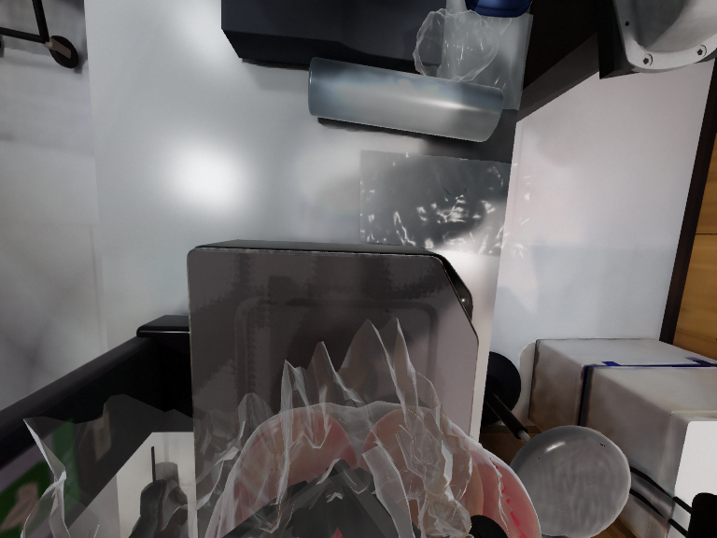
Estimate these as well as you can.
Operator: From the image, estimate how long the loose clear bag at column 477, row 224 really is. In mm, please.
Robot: 261 mm, roughly.
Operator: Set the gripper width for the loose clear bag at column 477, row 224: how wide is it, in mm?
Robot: 135 mm or so.
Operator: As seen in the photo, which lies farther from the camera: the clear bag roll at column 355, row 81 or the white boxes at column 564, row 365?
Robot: The white boxes, it's more distant.
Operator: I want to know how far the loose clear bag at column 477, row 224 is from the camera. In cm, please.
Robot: I'd say 42.2 cm.
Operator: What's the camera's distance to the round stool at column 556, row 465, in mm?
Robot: Roughly 786 mm from the viewpoint.
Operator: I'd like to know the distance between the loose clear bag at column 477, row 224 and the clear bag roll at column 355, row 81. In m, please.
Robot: ~0.257 m
